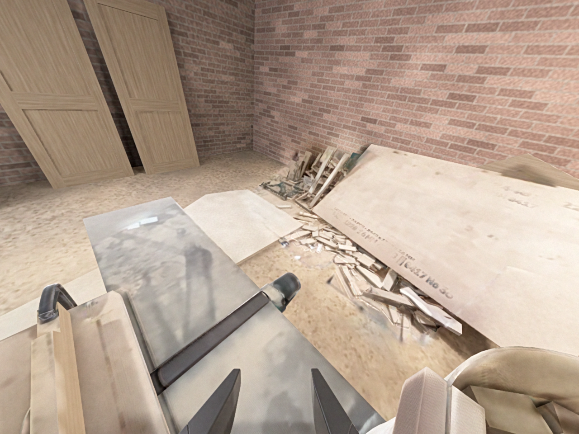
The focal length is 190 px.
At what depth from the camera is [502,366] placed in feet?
0.613

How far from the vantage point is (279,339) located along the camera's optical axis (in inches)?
19.38

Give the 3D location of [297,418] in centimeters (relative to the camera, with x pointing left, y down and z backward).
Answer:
(-1.6, 40.2, -37.8)

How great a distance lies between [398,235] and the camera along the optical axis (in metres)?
1.794

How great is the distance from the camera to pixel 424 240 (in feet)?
5.454

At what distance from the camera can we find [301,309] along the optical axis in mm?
1443

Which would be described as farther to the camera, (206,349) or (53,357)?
(206,349)

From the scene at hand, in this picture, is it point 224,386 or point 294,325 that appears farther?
point 294,325

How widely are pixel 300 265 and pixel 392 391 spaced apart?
1024mm

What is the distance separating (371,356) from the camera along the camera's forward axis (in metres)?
1.231

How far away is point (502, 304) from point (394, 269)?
25.55 inches

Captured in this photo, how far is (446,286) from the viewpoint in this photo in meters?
1.437

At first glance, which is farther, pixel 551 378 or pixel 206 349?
pixel 206 349

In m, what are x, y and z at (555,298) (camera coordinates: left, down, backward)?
(-1.605, 0.490, -1.146)

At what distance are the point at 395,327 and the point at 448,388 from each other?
1597mm

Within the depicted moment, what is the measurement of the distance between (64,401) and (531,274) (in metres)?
2.164

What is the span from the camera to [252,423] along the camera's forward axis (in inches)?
14.39
